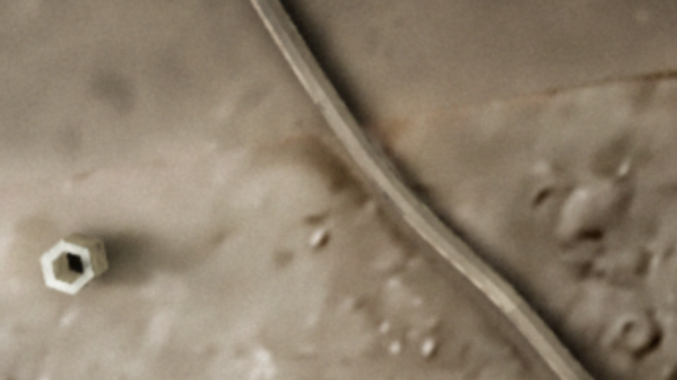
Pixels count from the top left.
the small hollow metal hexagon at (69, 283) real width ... 0.028 m
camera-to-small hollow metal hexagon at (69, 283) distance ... 0.292 m
